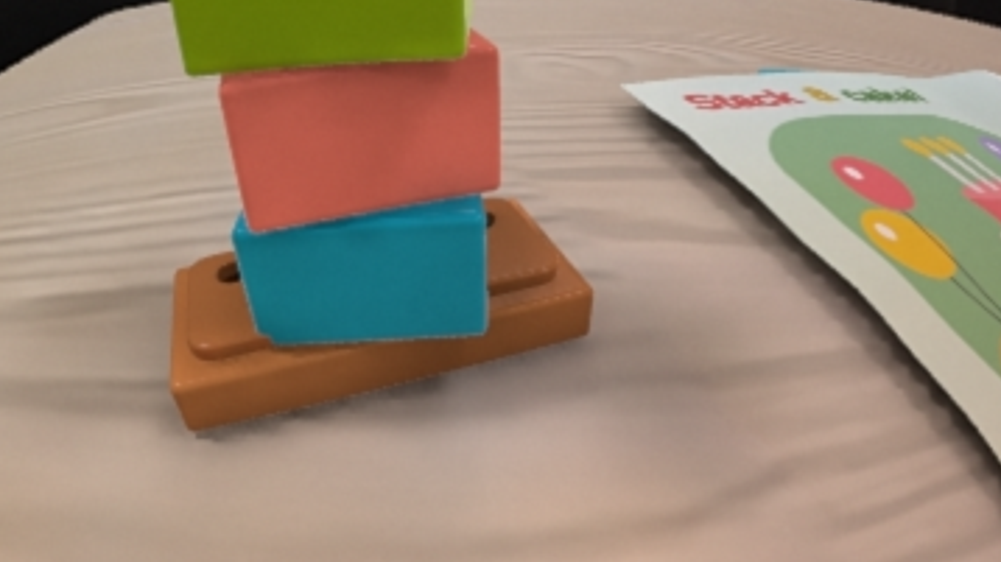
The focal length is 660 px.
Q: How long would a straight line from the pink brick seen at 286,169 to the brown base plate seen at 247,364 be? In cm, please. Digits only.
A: 3.0
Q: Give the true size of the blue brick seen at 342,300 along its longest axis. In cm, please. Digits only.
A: 3.1
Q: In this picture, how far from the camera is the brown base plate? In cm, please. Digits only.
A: 8.8
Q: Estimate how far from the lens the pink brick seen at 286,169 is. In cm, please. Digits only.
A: 7.3
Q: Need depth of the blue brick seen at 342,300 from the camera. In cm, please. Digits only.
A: 8.5
